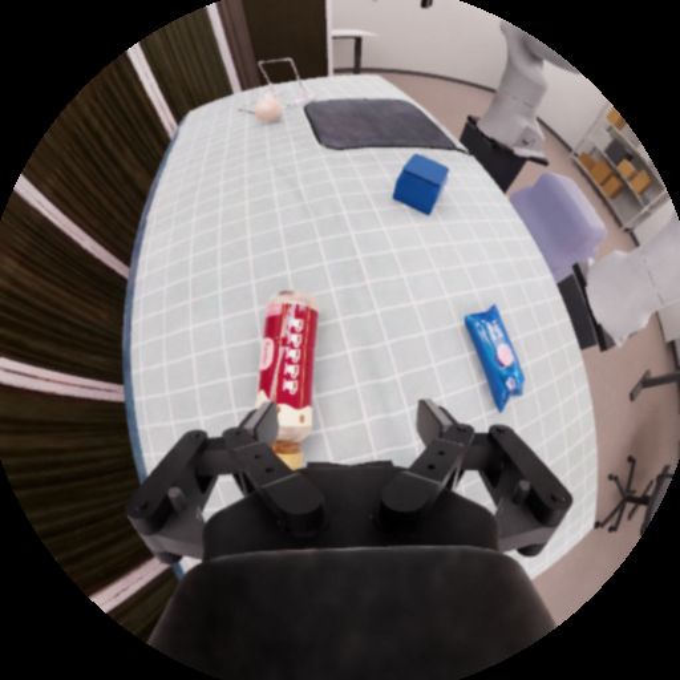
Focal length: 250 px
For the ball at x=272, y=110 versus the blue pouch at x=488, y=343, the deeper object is the ball.
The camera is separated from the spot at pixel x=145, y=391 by 25.5 cm.
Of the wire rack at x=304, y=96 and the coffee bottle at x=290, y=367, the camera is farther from the wire rack.
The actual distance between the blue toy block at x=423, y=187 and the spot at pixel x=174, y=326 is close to 38.1 cm.
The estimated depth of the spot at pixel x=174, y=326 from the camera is 27.8 cm.
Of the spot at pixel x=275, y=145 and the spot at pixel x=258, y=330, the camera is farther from the spot at pixel x=275, y=145.
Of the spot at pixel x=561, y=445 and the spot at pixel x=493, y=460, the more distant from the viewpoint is the spot at pixel x=561, y=445.
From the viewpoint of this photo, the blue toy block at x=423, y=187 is 27.9 cm away.
